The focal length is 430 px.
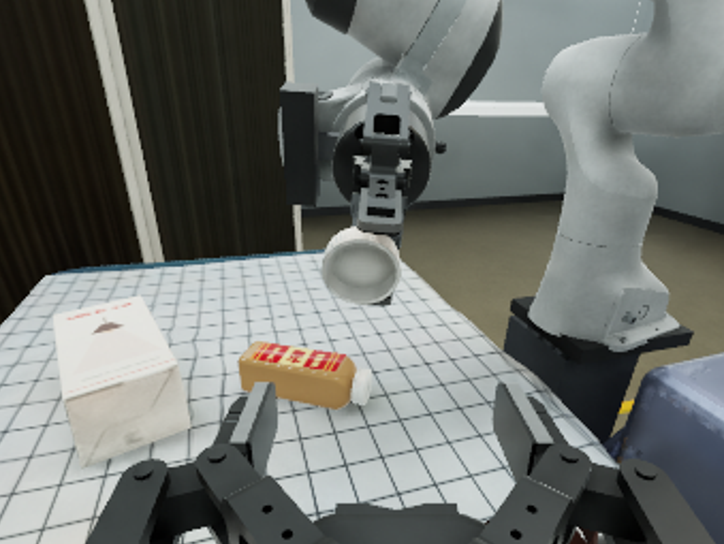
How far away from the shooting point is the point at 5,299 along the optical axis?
86.9 cm

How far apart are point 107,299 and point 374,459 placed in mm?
579

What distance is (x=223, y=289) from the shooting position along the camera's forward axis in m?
0.81

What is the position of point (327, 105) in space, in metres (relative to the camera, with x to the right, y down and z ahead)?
(-0.026, -0.127, 0.356)

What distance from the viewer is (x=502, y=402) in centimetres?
15.5

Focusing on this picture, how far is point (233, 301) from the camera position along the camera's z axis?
0.76 m

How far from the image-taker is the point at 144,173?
3.563 ft

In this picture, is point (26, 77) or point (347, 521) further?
point (26, 77)

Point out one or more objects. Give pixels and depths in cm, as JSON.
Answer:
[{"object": "light brown drink bottle", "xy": [295, 370], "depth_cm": 49.0}, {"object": "white lamp box", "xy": [105, 400], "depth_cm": 40.3}]

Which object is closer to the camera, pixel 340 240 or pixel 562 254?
pixel 340 240

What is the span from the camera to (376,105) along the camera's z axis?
0.836 ft

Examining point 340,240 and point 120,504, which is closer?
point 120,504

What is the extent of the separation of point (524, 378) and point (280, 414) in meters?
0.32

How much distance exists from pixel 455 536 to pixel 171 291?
791 mm

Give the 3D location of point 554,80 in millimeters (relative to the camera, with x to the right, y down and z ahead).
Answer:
(258, -250, 604)

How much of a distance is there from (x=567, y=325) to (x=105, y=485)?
0.60 m

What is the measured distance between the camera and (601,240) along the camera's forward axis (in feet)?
1.90

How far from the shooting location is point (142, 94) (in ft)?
3.46
